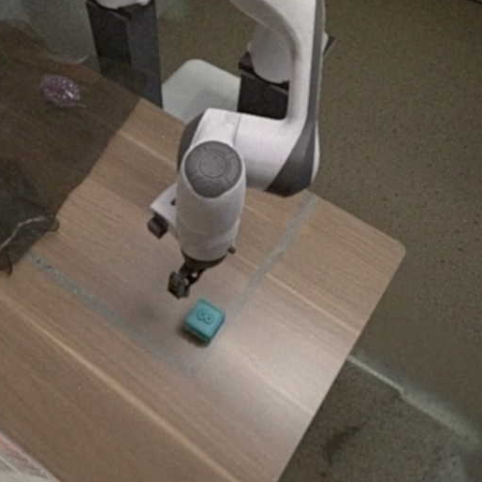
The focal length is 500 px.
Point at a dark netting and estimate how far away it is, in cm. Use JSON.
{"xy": [15, 174], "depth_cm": 110.1}
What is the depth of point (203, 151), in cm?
58.2
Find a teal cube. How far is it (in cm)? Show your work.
Pixel: (203, 317)
Edges: (190, 311), (219, 329)
Size in pixels = sqrt((219 - 190)^2 + (329 - 311)^2) = 34 px
Actual size ≈ 6.1 cm
Distance from the camera = focal length * actual size / size in pixels = 500 * 6.1 / 34 = 89.7 cm
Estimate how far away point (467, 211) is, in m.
2.017
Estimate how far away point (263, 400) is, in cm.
88.1
